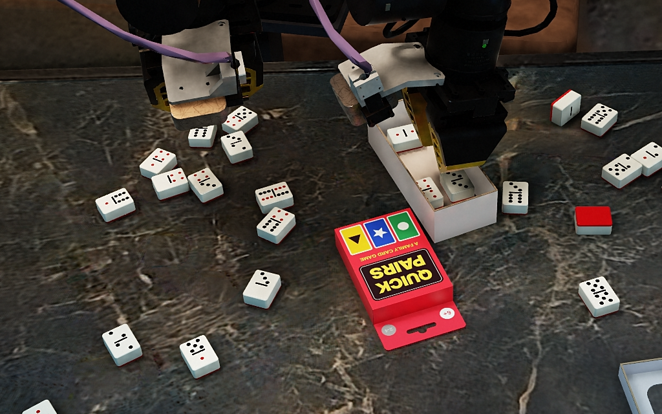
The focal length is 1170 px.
[request] How far away does the point at (136, 380) sit from the point where this was shot?
[reply] 35.5 inches.
[request] Which is further off, the point at (305, 114) or the red card pack at (414, 280)?
[reply] The point at (305, 114).
[request] What is the distance between the camera and the tile at (602, 305)?
[reply] 35.7 inches.
[request] From where this photo was taken, how far away is the point at (565, 26)?
[reply] 56.6 inches.
[request] Camera distance of the point at (108, 213)?
[reply] 40.1 inches.
[request] Which is nearer to the camera, would you say: the point at (134, 13) or the point at (213, 247)?
[reply] The point at (134, 13).
